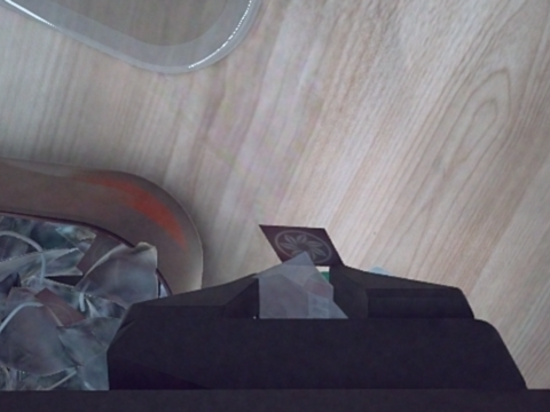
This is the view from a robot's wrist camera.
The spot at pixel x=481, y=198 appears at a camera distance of 30 centimetres.
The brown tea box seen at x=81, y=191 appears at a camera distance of 27 centimetres.
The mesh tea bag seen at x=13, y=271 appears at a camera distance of 26 centimetres.
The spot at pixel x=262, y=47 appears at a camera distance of 28 centimetres.
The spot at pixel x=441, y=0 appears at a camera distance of 28 centimetres.
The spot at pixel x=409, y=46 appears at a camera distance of 28 centimetres.
